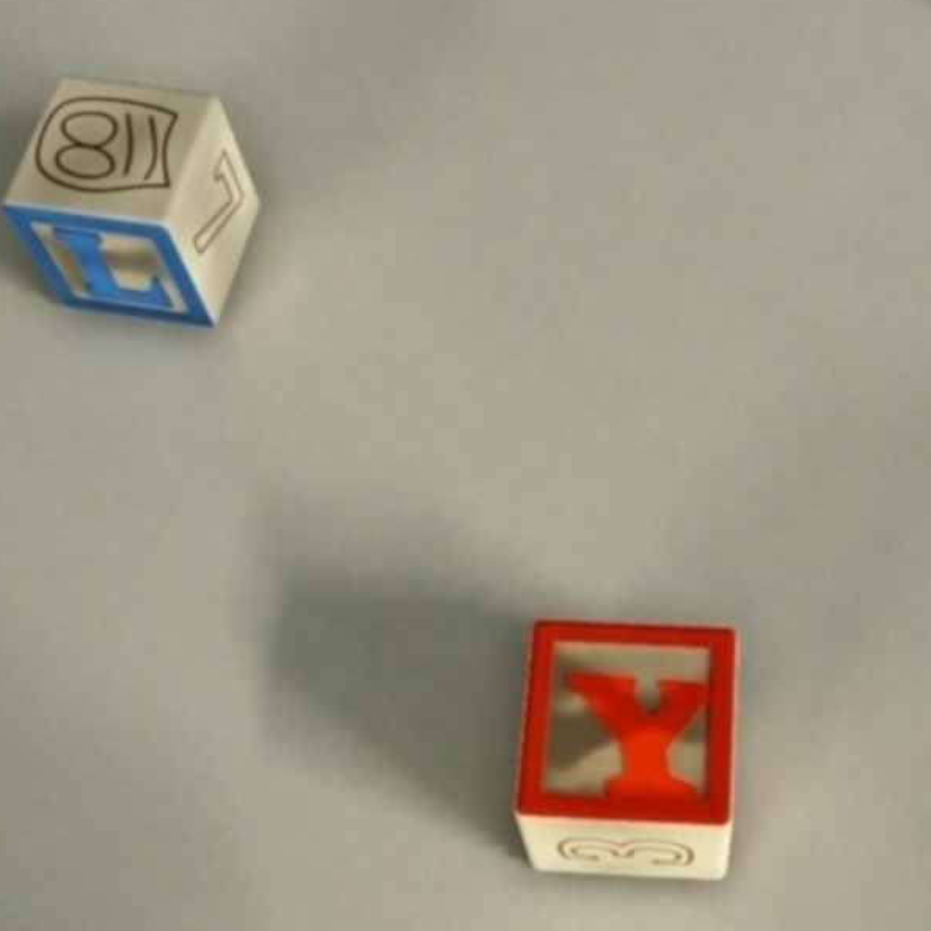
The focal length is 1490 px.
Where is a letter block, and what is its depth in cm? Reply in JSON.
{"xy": [94, 206], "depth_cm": 25.1}
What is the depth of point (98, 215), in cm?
25.0
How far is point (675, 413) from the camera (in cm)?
26.7
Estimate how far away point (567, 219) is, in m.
0.29
